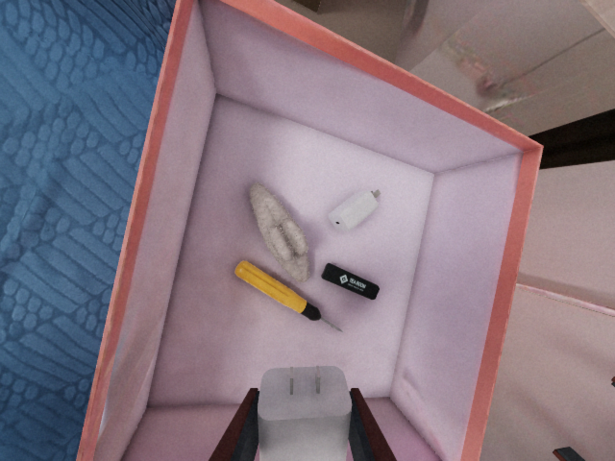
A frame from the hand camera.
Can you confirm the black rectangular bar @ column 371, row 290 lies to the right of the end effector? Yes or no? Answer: yes
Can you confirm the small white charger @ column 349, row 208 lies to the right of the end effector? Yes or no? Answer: yes
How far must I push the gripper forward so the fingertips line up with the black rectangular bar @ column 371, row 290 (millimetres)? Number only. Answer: 152
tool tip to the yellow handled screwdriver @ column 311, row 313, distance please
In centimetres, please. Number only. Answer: 12.9
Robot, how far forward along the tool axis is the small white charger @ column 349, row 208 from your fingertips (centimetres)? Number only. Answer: 9.5
